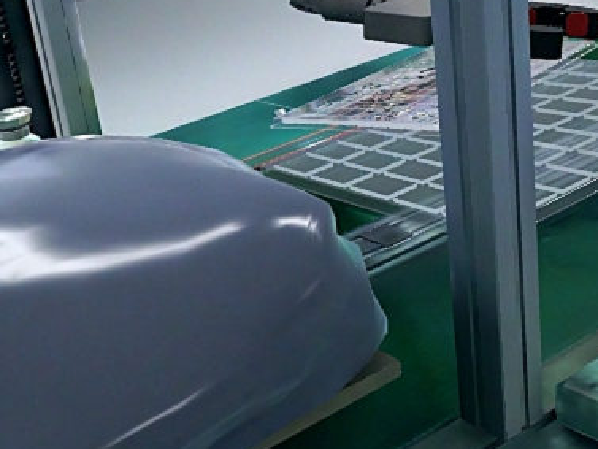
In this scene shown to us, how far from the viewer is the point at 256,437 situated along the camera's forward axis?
0.516 m

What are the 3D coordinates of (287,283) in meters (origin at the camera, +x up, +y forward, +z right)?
(-0.031, 0.505, -0.006)

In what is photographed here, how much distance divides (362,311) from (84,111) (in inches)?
22.79

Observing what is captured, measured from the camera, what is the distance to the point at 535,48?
1329mm

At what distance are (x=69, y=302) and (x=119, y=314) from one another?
0.026 meters

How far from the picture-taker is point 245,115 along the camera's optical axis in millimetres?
1463

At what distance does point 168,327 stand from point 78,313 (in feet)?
0.148

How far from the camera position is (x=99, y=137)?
0.709m

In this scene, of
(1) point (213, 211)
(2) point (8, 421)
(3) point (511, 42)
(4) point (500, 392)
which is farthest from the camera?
(4) point (500, 392)

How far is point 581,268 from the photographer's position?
0.886 m

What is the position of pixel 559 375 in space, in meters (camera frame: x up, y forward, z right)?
(-0.108, 0.721, 0.185)

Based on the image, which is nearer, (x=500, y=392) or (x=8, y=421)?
(x=8, y=421)

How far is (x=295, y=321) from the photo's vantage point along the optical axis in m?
0.500

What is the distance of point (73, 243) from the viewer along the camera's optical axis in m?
0.498

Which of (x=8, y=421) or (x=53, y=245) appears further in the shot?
(x=53, y=245)

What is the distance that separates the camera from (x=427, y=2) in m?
1.488

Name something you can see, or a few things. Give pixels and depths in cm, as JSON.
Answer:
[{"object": "conveyor rail", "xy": [421, 234], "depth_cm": 98.1}, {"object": "metal post", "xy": [59, 54], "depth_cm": 100.4}, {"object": "clear parts tray", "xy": [299, 118], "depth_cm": 134.1}]

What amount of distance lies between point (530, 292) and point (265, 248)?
0.673 feet
